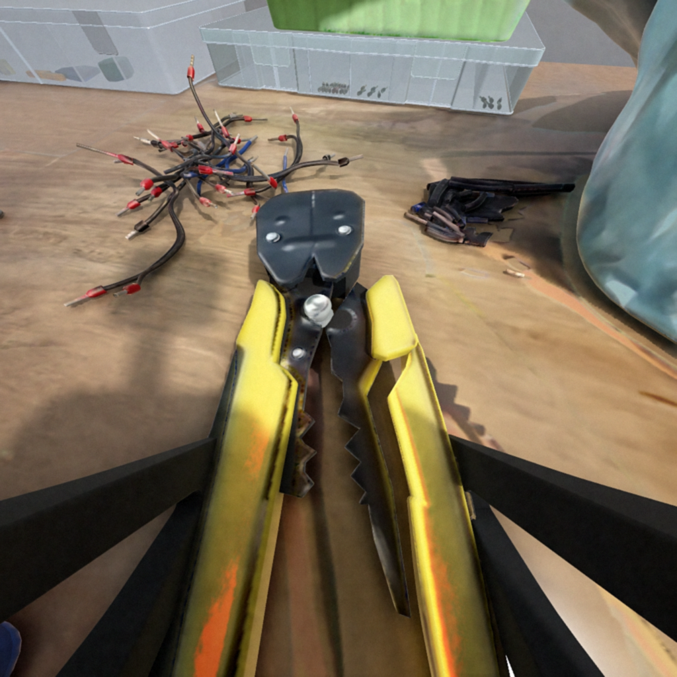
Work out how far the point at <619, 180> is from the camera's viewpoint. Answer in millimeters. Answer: 108
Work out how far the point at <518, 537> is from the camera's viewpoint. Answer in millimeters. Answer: 67
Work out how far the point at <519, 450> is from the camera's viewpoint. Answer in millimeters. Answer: 78
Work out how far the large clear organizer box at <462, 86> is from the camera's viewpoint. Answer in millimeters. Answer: 217
